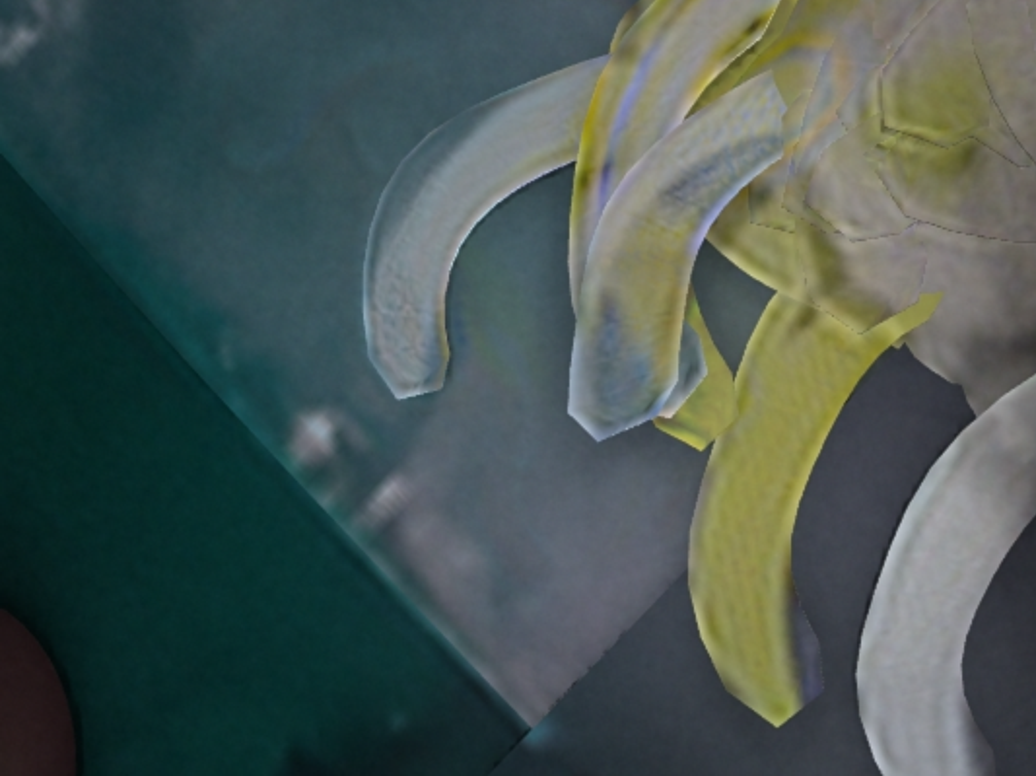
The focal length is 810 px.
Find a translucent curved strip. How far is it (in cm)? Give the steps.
Pixel: (622, 380)
Edges: (580, 423), (737, 87)
Span in the image = sqrt((737 - 580)^2 + (423 - 87)^2) = 371 px
Physical span: about 5.6 cm
Distance from the camera = focal length * physical span / span in the image = 810 * 5.6 / 371 = 12.2 cm
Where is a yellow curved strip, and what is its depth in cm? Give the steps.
Pixel: (807, 356)
Edges: (730, 692), (842, 323)
Span in the image = sqrt((842 - 730)^2 + (692 - 323)^2) = 386 px
Physical span: about 5.5 cm
Distance from the camera = focal length * physical span / span in the image = 810 * 5.5 / 386 = 11.5 cm
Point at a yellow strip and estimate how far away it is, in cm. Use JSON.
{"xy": [706, 419], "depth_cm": 11.7}
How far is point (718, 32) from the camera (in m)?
0.121
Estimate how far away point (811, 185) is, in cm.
11.8
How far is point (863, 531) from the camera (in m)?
0.115
